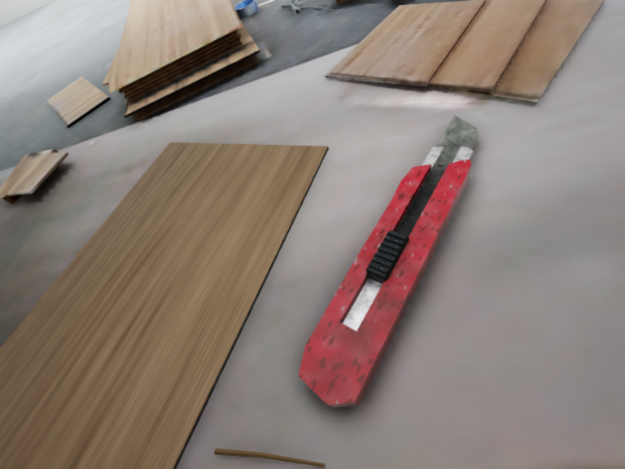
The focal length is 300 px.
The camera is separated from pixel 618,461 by 86 mm.
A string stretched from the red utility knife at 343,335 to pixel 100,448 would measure 119 mm.
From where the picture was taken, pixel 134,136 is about 300 mm away.
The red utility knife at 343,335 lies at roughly 119 mm from the camera.
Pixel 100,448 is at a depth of 130 mm.
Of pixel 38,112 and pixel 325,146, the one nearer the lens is pixel 325,146.
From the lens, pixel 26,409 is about 153 mm away.
